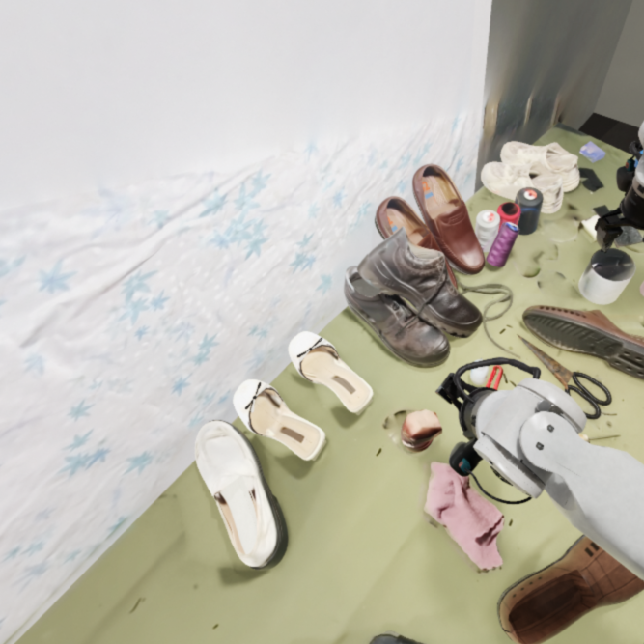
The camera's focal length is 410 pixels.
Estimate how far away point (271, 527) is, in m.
0.707
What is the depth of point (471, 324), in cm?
86.5
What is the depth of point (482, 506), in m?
0.718
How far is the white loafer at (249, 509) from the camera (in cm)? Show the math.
Actual size ≈ 28.6 cm
Edge pixels: (209, 421), (275, 566)
Size in pixels = √((275 - 209)² + (566 - 421)²) = 159 px
Distance = focal length · actual size / size in pixels = 410 · 28.6 / 159 = 73.7 cm
